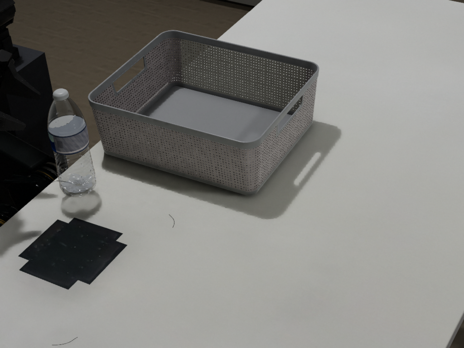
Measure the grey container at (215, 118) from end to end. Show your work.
Actual span: about 39.4 cm
Opposite edges: (97, 86), (303, 134)
Span in pixels = sqrt((303 - 97)^2 + (134 - 86)^2) = 212 px
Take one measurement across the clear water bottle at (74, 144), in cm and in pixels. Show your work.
Actual span: about 6.3 cm
Opposite edges: (52, 149), (89, 142)
Span in pixels = sqrt((89 - 52)^2 + (149 - 142)^2) = 38 px
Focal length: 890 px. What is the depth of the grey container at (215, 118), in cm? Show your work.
Depth = focal length * actual span / span in pixels = 890 * 39.4 / 212 = 165.4 cm
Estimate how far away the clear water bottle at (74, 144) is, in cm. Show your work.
Depth = focal length * actual span / span in pixels = 890 * 6.3 / 38 = 147.6 cm
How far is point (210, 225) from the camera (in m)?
1.506
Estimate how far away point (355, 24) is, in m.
2.041
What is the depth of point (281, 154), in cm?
161.5
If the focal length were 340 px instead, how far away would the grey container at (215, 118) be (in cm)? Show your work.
Depth = focal length * actual span / span in pixels = 340 * 39.4 / 212 = 63.2 cm
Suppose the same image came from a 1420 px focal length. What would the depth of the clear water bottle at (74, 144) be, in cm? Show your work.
Depth = focal length * actual span / span in pixels = 1420 * 6.3 / 38 = 235.4 cm
